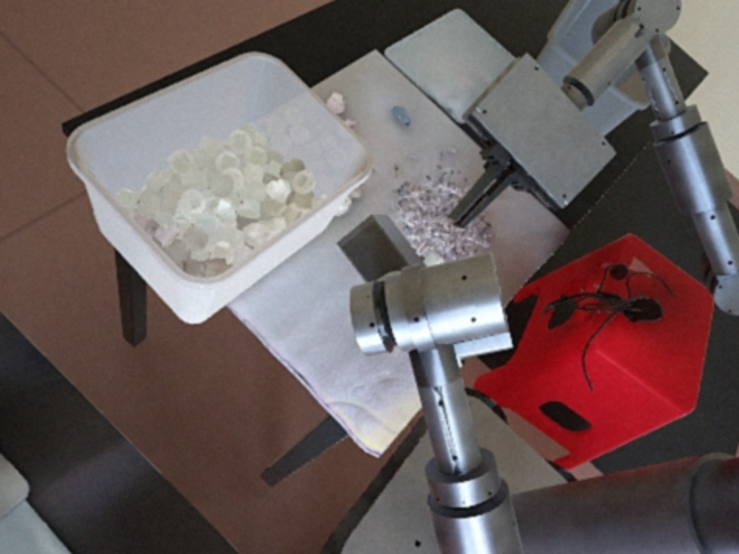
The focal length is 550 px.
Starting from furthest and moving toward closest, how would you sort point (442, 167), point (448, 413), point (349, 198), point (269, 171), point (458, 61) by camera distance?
point (458, 61)
point (442, 167)
point (349, 198)
point (269, 171)
point (448, 413)

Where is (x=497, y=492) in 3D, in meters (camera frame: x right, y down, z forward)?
(0.091, 0.154, 0.385)

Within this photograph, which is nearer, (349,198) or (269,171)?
(269,171)

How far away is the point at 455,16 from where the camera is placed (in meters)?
1.09

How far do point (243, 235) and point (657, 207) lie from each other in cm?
209.2

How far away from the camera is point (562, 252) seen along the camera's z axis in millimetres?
1948

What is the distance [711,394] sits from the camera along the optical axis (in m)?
1.89

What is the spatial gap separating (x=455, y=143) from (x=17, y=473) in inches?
29.32

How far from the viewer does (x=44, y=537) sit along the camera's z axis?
479mm

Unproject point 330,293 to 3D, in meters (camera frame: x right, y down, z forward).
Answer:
(-0.050, 0.021, 0.697)

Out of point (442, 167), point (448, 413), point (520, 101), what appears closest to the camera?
point (448, 413)

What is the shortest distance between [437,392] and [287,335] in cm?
31.9

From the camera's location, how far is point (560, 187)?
606 mm

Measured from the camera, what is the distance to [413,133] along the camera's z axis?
2.921ft

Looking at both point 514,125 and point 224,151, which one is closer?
point 514,125

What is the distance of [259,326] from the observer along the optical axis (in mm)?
643

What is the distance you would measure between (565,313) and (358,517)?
3.393ft

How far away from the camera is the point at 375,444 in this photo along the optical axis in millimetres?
627

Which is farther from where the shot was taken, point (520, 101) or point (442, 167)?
point (442, 167)

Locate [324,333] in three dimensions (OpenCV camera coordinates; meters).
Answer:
(-0.056, 0.070, 0.666)

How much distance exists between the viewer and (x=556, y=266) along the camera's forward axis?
6.251 ft

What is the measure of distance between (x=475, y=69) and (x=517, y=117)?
1.628ft

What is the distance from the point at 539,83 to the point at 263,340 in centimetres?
41.4
